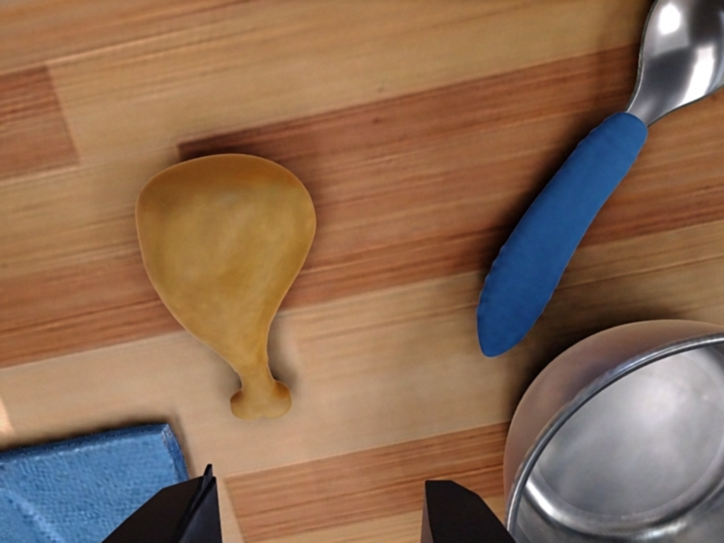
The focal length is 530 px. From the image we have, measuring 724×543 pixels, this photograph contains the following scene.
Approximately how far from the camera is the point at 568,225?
0.168 m

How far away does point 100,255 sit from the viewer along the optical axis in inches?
6.90

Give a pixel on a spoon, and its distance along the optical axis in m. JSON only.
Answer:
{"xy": [566, 211], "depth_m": 0.167}

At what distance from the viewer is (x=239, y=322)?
154 mm

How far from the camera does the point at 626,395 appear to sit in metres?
0.194

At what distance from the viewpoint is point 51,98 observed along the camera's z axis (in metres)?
0.162

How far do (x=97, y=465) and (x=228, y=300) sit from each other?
0.090m

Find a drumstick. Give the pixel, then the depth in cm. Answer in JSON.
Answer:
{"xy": [228, 212], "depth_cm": 13.6}

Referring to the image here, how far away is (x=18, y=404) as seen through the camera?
189 millimetres

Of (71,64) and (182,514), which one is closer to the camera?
(182,514)

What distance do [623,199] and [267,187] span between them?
11.7 cm

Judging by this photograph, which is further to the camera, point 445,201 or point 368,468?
point 368,468

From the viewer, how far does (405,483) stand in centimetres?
20.2

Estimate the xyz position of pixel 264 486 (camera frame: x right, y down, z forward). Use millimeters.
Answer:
(-37, 81, 201)

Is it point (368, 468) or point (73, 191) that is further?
point (368, 468)

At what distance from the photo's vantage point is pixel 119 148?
6.54 inches

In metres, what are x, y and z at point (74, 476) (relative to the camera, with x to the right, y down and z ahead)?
(-0.101, 0.072, 0.187)

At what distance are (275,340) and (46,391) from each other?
0.083 metres

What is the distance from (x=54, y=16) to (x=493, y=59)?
0.131 meters
